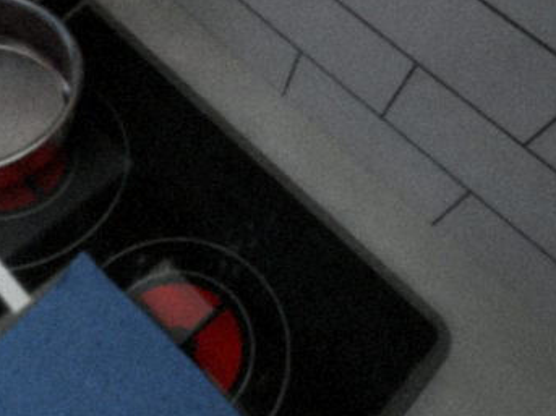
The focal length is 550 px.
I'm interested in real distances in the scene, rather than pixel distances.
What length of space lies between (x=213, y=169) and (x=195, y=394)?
0.101 m

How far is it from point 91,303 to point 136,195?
54mm

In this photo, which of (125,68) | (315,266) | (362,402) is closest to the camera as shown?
(362,402)

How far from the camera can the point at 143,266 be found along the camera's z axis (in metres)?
0.232

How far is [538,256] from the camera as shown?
0.243 meters

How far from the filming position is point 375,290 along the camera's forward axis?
252 mm

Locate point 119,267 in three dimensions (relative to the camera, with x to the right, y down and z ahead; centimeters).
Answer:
(-6.8, 2.5, 23.0)

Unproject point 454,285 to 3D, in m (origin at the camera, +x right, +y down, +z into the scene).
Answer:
(0.081, 0.035, 0.267)

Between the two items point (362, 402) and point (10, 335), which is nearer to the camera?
point (10, 335)

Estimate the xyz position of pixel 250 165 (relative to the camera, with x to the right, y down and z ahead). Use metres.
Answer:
(-0.014, -0.021, 0.264)

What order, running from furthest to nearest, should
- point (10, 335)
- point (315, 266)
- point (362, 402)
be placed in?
point (315, 266)
point (362, 402)
point (10, 335)

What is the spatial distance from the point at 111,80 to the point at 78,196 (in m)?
0.066

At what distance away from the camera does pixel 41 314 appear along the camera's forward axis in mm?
210

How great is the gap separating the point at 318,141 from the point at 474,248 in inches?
3.51

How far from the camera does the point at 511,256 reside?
25.4cm

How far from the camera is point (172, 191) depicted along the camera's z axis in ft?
0.819

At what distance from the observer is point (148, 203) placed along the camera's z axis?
0.245m

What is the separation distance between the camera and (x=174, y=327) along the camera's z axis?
0.738 ft

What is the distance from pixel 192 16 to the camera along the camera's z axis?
301 mm

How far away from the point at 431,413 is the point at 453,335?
0.117ft

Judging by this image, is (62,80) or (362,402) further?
(62,80)

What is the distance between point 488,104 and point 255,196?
10.6cm
